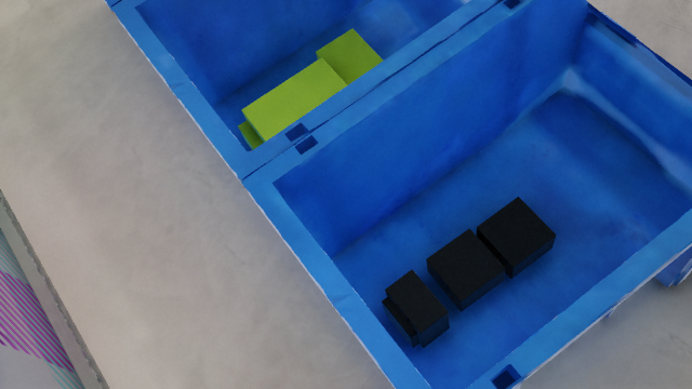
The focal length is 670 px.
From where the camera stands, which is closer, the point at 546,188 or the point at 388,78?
the point at 388,78

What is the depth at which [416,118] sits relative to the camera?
36.3 cm

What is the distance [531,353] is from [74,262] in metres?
0.315

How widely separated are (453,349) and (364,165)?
0.117 m

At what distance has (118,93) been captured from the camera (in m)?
0.512

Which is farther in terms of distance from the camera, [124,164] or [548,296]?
[124,164]

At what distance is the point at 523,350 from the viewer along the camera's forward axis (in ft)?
0.883

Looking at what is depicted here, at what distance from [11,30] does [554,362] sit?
0.494 m

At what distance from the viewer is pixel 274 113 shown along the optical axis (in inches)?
16.92

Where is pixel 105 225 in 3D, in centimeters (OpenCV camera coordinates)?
(-16.4, 2.1, 46.0)

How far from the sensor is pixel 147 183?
1.543ft

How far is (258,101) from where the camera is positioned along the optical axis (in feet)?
1.431

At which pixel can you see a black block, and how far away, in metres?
(516, 226), 0.385 metres

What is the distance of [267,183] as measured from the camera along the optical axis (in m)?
0.323

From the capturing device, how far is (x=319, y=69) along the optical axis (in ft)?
1.445

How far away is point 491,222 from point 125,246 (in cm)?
24.0

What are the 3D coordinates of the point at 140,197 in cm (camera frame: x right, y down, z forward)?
(-14.3, 0.2, 46.6)

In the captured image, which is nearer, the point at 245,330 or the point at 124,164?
the point at 245,330
